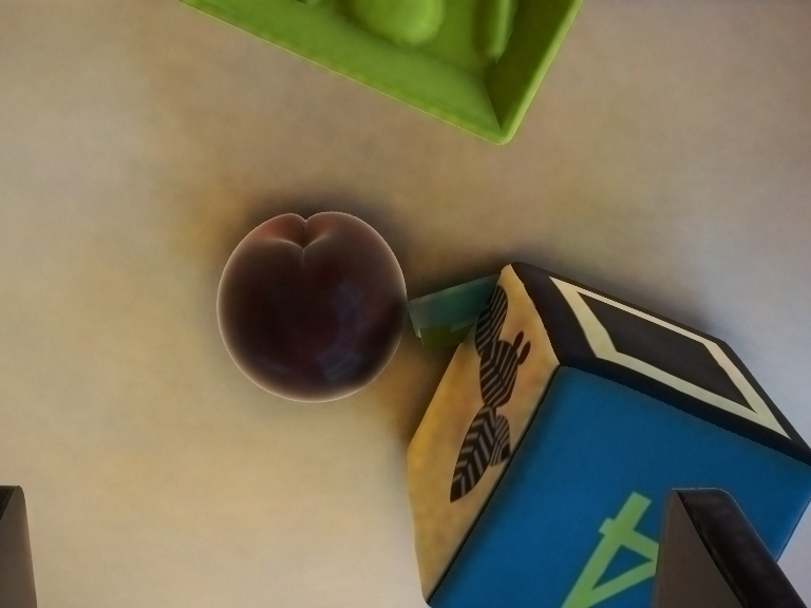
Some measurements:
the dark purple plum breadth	2.1 inches
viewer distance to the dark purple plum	11.5 inches
